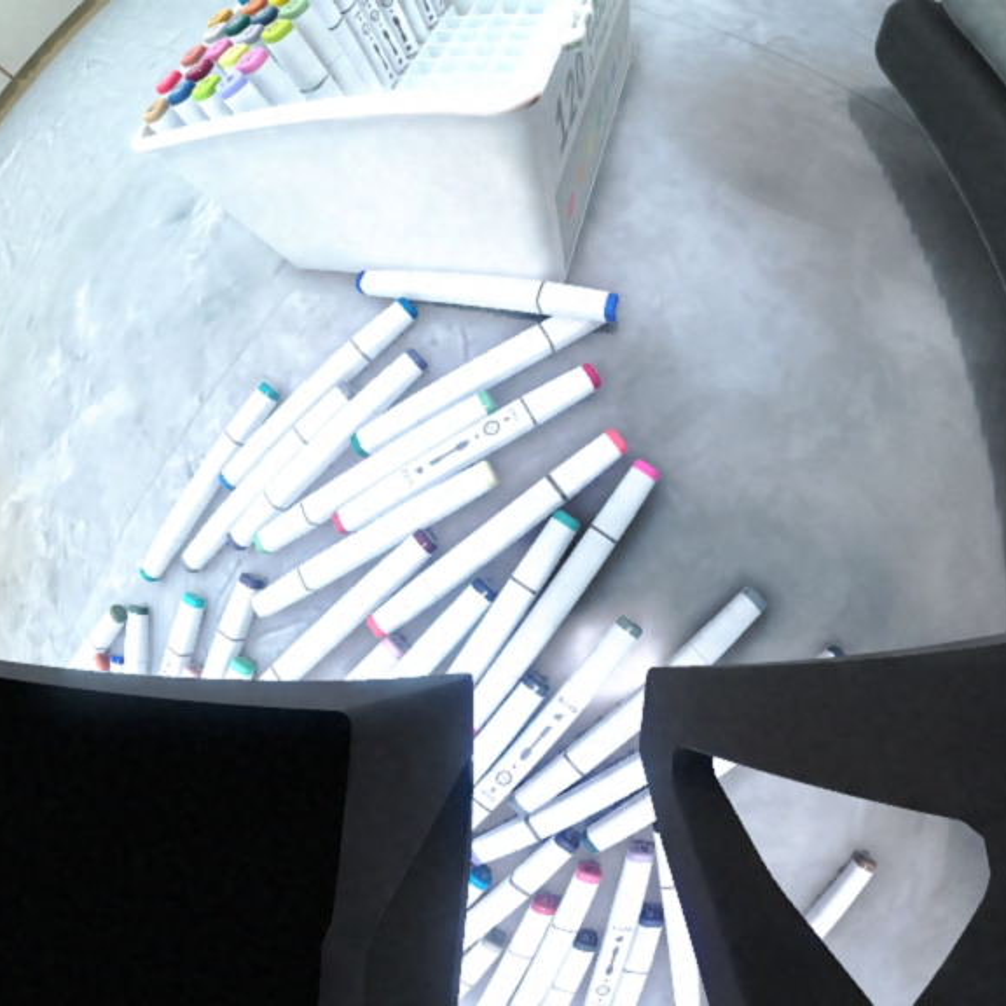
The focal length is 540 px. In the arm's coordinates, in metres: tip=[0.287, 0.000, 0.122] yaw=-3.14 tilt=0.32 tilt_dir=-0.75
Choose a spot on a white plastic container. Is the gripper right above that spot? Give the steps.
White plastic container: pixel (330, 172)
Going straight down, the gripper lands at: (598, 619)
Error right in the image ~ -0.097 m
Error up in the image ~ 0.186 m
Image right, in the arm's axes = (cos(yaw), sin(yaw)) = (cos(-3.14), sin(-3.14)) = (-1.000, -0.002)
Image up, in the arm's axes = (-sin(yaw), cos(yaw)) = (0.002, -1.000)
Move = error right * image right + error up * image up = -0.097 * (-1.000, -0.002) + 0.186 * (0.002, -1.000) = (0.097, -0.186) m
Goal = tip + move = (0.287, 0.000) + (0.097, -0.186) = (0.384, -0.186) m
Distance to move = sqrt(0.097**2 + (-0.186)**2) = 0.210 m
Lined up (within 0.02 m)? 0.210 >= 0.02, so no
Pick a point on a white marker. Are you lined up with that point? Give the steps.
White marker: pixel (828, 916)
Going straight down, the gripper lands at: (598, 619)
Error right in the image ~ 0.132 m
Error up in the image ~ -0.165 m
Image right, in the arm's axes = (cos(yaw), sin(yaw)) = (cos(-3.14), sin(-3.14)) = (-1.000, -0.002)
Image up, in the arm's axes = (-sin(yaw), cos(yaw)) = (0.002, -1.000)
Move = error right * image right + error up * image up = 0.132 * (-1.000, -0.002) + (-0.165) * (0.002, -1.000) = (-0.132, 0.165) m
Goal = tip + move = (0.287, 0.000) + (-0.132, 0.165) = (0.155, 0.165) m
Distance to move = sqrt((-0.132)**2 + 0.165**2) = 0.211 m
Lined up (within 0.02 m)? 0.211 >= 0.02, so no
